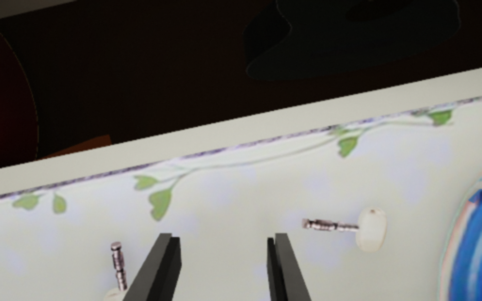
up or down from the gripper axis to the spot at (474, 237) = down
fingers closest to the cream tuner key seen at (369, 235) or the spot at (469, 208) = the cream tuner key seen at (369, 235)
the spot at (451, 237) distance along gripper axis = 4.5 cm
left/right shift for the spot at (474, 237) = right by 11.8 cm
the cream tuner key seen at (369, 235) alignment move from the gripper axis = right by 7.0 cm and down by 1.9 cm
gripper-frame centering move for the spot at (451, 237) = right by 11.4 cm and down by 2.3 cm
